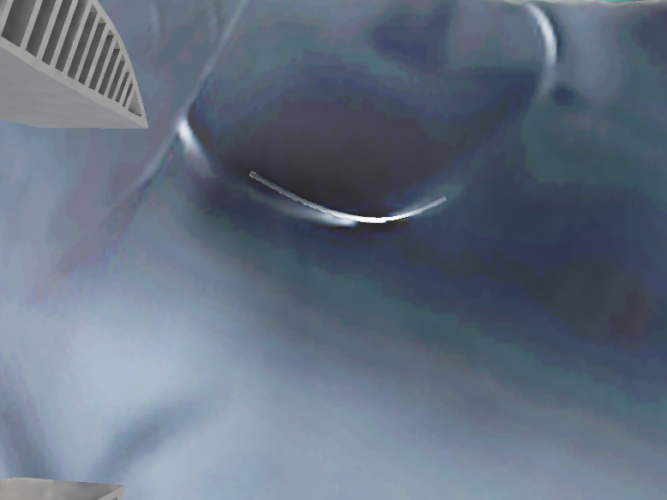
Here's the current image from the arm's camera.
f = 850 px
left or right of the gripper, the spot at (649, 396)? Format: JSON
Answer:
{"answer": "right"}
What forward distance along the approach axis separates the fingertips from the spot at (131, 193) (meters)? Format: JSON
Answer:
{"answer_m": 0.040}
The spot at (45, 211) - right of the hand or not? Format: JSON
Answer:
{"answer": false}
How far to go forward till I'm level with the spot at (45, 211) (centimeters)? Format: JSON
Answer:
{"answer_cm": 4.3}
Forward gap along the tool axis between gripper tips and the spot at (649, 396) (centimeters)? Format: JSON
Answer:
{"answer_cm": 2.1}
